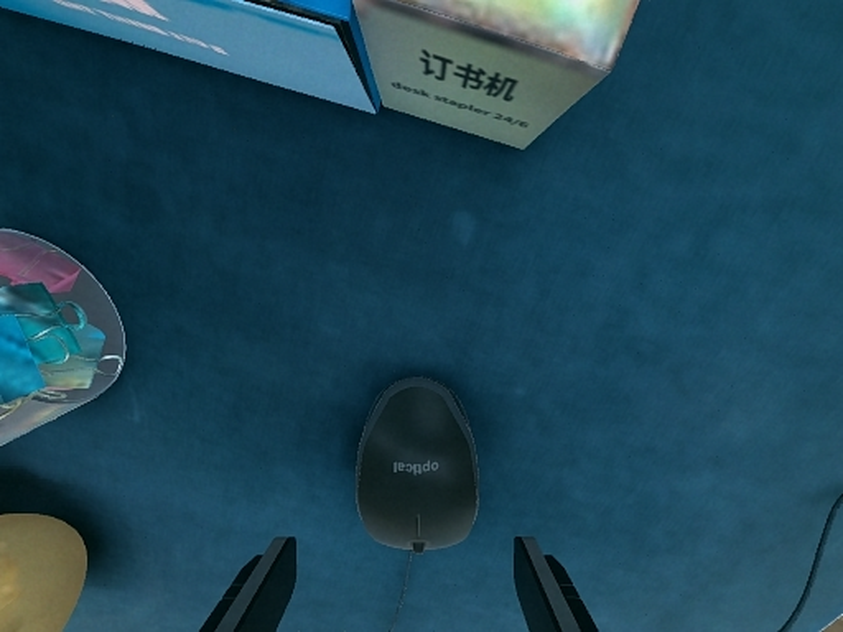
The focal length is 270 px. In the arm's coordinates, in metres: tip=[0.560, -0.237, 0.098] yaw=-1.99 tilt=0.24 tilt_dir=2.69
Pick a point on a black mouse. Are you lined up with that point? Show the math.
Black mouse: pixel (395, 448)
Spot straight below the gripper: (407, 514)
Gap right in the image ≈ -0.005 m
Gap up in the image ≈ 0.031 m
Image right, in the arm's axes = (cos(yaw), sin(yaw)) = (cos(-1.99), sin(-1.99)) = (-0.407, -0.913)
Image up, in the arm's axes = (-sin(yaw), cos(yaw)) = (0.913, -0.407)
Move = gap right × image right + gap up × image up = -0.005 × (-0.407, -0.913) + 0.031 × (0.913, -0.407) = (0.030, -0.008) m
Goal = tip + move = (0.560, -0.237) + (0.030, -0.008) = (0.590, -0.245) m
Distance to move = √(0.030² + (-0.008)²) = 0.031 m
Lined up (within 0.02 m)? 0.031 ≥ 0.02, so no
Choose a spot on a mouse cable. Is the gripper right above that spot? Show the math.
Mouse cable: pixel (807, 593)
Spot straight below the gripper: (407, 514)
Gap right in the image ≈ 0.219 m
Gap up in the image ≈ -0.066 m
Image right, in the arm's axes = (cos(yaw), sin(yaw)) = (cos(-1.99), sin(-1.99)) = (-0.407, -0.913)
Image up, in the arm's axes = (-sin(yaw), cos(yaw)) = (0.913, -0.407)
Move = gap right × image right + gap up × image up = 0.219 × (-0.407, -0.913) + (-0.066) × (0.913, -0.407) = (-0.149, -0.173) m
Goal = tip + move = (0.560, -0.237) + (-0.149, -0.173) = (0.411, -0.410) m
Distance to move = √((-0.149)² + (-0.173)²) = 0.228 m
Lined up (within 0.02 m)? 0.228 ≥ 0.02, so no
